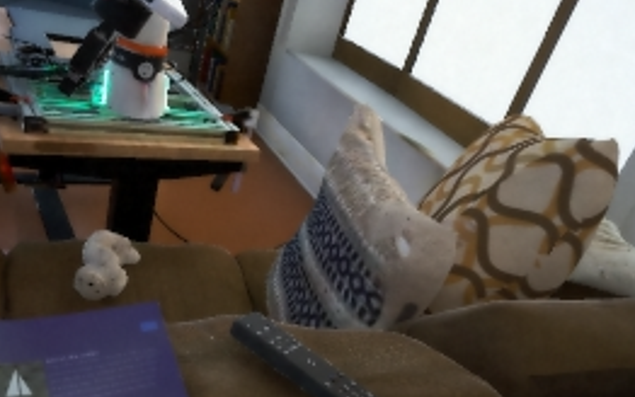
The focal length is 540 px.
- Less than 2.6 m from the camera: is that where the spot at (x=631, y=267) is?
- Yes.
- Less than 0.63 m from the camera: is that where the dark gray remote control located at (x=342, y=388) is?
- Yes.
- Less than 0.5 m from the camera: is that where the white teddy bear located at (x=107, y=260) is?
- No.
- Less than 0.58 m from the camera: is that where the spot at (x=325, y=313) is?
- No.
